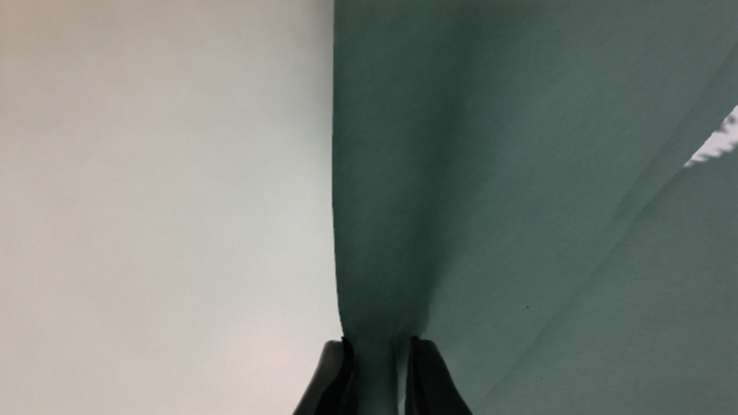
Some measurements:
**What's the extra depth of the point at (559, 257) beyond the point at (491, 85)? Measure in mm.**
55

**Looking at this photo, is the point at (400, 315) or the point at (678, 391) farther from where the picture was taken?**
point at (678, 391)

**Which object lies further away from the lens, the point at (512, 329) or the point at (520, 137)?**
point at (512, 329)

